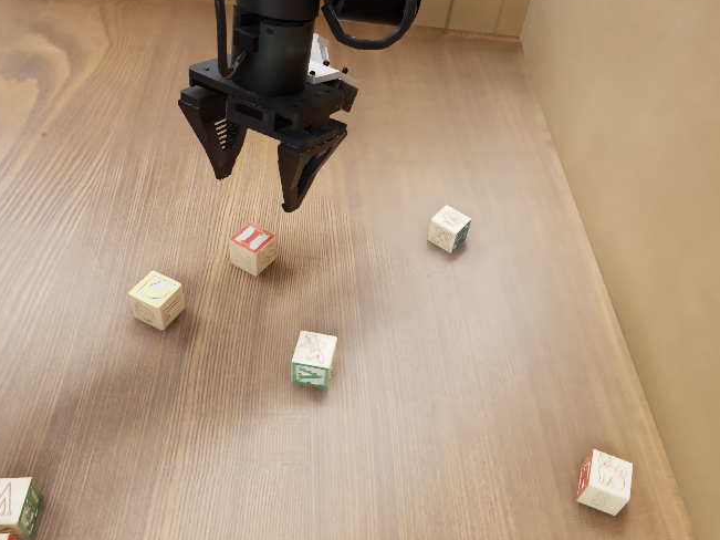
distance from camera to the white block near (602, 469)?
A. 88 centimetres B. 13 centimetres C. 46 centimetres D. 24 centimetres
C.
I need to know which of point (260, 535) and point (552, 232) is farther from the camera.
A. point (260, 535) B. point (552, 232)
B.
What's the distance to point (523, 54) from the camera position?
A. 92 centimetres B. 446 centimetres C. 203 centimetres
A.
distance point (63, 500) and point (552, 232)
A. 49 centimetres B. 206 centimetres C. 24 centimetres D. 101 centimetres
A.
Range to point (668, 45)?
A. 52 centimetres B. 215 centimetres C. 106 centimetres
A.
